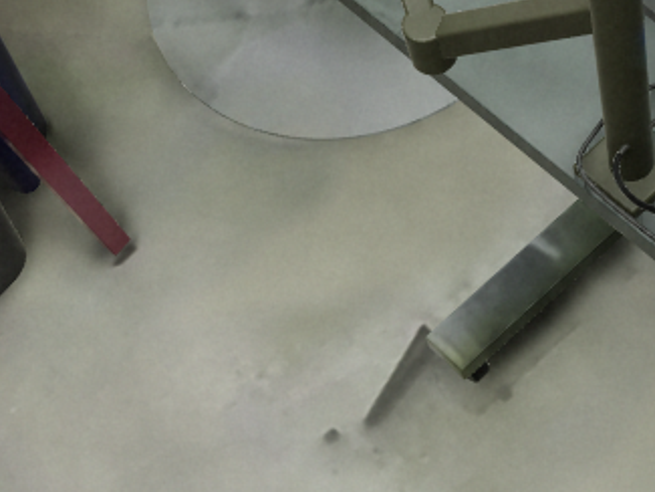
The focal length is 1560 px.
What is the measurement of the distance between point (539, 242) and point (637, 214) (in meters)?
0.842

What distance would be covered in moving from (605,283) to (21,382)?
2.559 ft

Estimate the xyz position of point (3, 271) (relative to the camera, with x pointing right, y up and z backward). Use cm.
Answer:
(-43.2, -3.5, -212.8)

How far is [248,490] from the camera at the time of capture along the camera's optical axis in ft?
6.379

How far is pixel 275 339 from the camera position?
2035mm

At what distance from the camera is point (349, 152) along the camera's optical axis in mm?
2144

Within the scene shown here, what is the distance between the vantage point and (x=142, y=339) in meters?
2.081

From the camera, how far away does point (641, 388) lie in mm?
1887

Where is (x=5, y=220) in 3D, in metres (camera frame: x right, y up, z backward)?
(-0.420, 0.031, -2.090)

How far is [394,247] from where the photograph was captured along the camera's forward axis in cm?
205.9

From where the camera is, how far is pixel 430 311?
2.003 metres

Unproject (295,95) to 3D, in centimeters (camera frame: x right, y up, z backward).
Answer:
(-4.3, 20.6, -218.9)

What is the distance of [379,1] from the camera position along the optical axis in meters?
1.212

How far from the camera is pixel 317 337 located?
2023 millimetres

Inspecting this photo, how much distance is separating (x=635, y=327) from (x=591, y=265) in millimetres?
106
